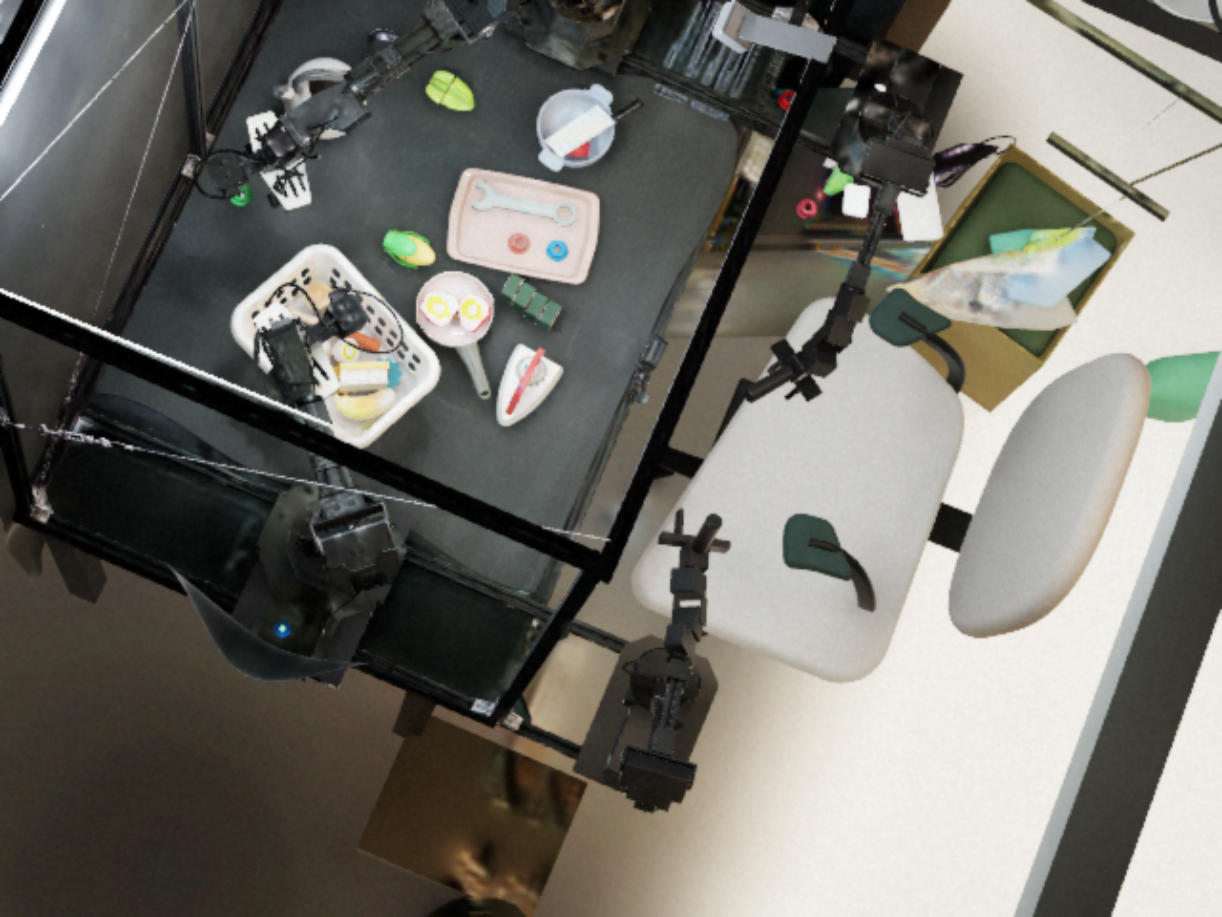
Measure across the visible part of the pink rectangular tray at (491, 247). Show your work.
Real size ≈ 22.7 cm
Edge pixels: (450, 211), (597, 240)
Apparent size = √((597 - 450)² + (240 - 211)²) = 150 px
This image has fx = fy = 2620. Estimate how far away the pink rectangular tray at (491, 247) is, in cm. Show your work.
Distance from the camera = focal length × real size / apparent size = 2620 × 22.7 / 150 = 396.5 cm
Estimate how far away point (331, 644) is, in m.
3.801
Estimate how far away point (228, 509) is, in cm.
385.9
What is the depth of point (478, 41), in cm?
369.1
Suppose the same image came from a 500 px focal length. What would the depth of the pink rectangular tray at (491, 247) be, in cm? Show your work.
Distance from the camera = focal length × real size / apparent size = 500 × 22.7 / 150 = 75.7 cm
